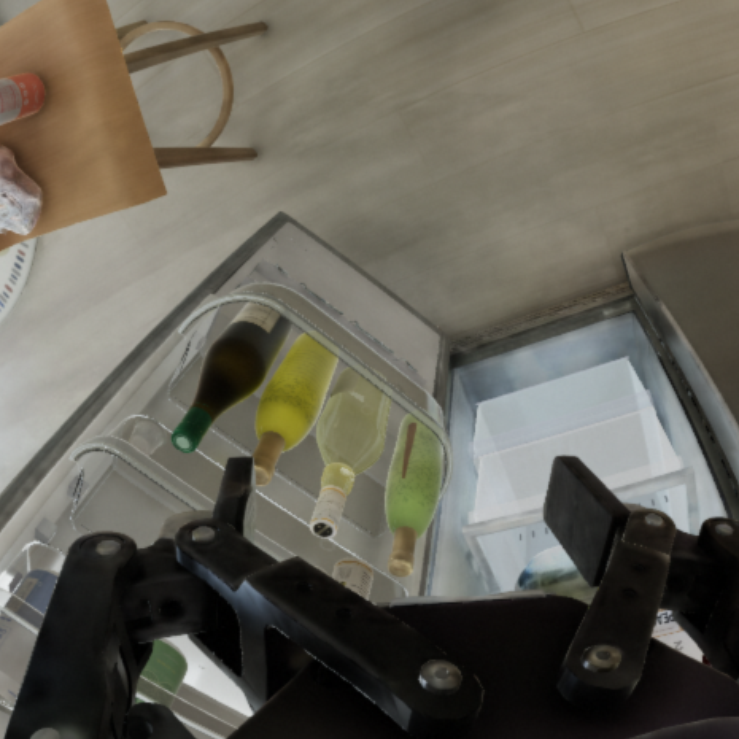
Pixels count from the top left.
**Question:** Is it the white drawer @ 642,452 or the plastic bag @ 5,205 that's closer to the camera?
(A) the plastic bag
(B) the white drawer
**Answer:** (A)

**Question:** Is it the light green bottle @ 426,450 or the point at 270,439 that's closer to the camera?
(A) the point at 270,439
(B) the light green bottle @ 426,450
**Answer:** (A)

**Question:** Is it the point at 350,638 or the yellow bottle @ 296,375 that's closer to the camera?
(A) the point at 350,638
(B) the yellow bottle @ 296,375
**Answer:** (A)

**Question:** Is it the pale yellow-green bottle @ 355,428 or the point at 256,188 that's closer to the camera?
(A) the point at 256,188
(B) the pale yellow-green bottle @ 355,428
**Answer:** (B)

**Question:** Is it the point at 148,272 or the dark wine bottle @ 242,348 that's closer to the camera?
(A) the point at 148,272
(B) the dark wine bottle @ 242,348
**Answer:** (B)

**Question:** Estimate how far the plastic bag @ 5,205 lies from the dark wine bottle @ 242,348 in the physical scene.
(A) 14.5 in
(B) 8.4 in
**Answer:** (A)

